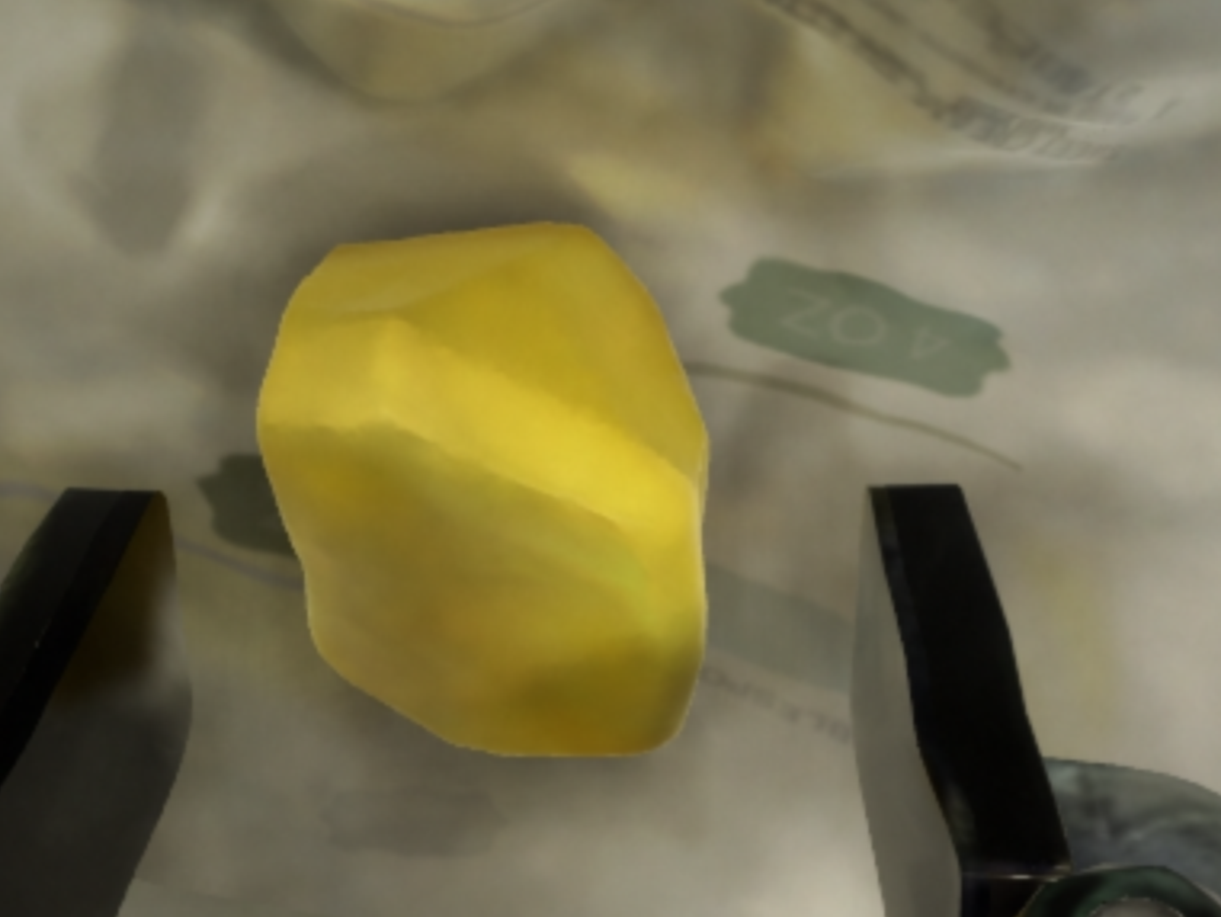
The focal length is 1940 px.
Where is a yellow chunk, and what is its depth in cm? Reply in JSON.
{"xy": [463, 444], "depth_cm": 12.5}
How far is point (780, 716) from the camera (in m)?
0.174
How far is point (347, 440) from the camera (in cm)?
12.3
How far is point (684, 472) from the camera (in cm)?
13.8
